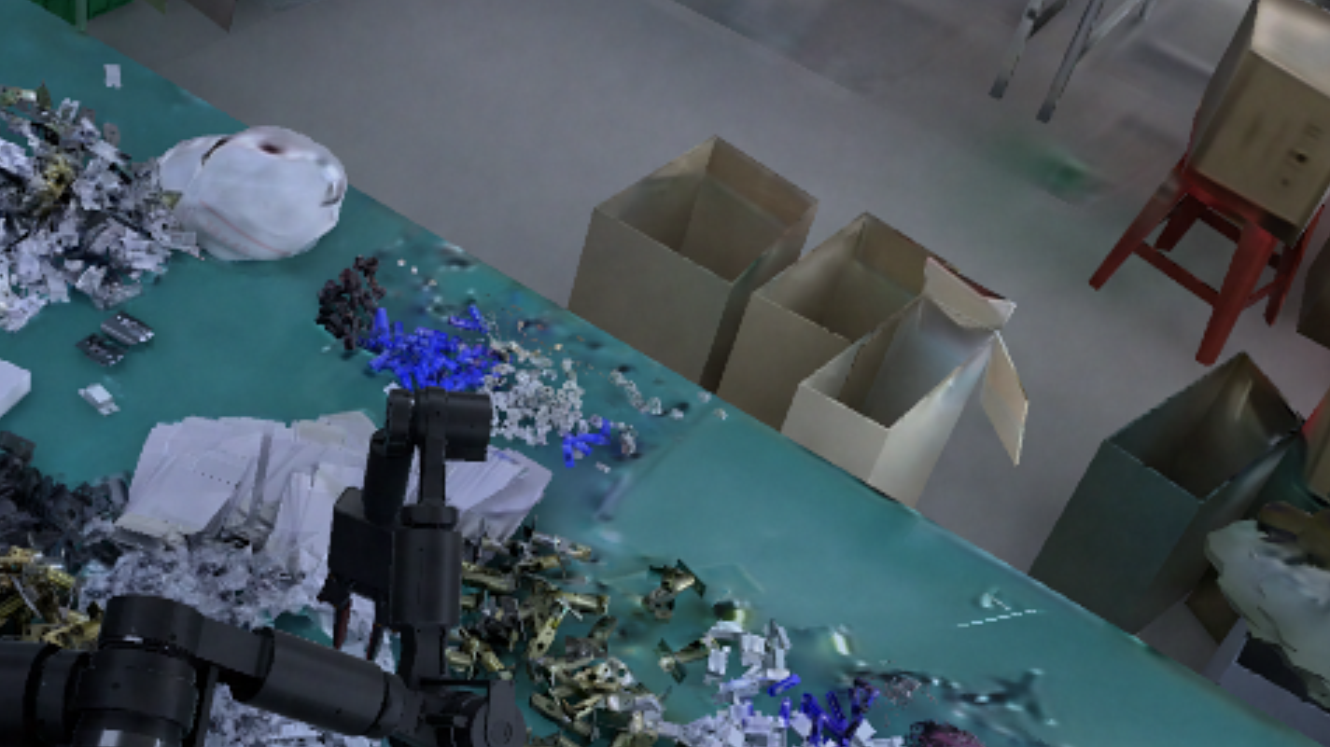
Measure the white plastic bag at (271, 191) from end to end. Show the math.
Real size ≈ 28.5 cm
Edge pixels: (165, 211), (347, 178)
Size in pixels = √((347 − 165)² + (211 − 178)²) = 185 px
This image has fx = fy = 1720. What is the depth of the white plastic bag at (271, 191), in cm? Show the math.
Distance from the camera = focal length × real size / size in pixels = 1720 × 28.5 / 185 = 265.0 cm
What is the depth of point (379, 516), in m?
1.829
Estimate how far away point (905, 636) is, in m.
2.441
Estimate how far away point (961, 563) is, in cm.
258.2
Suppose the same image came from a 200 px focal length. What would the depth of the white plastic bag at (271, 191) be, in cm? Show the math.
Distance from the camera = focal length × real size / size in pixels = 200 × 28.5 / 185 = 30.8 cm
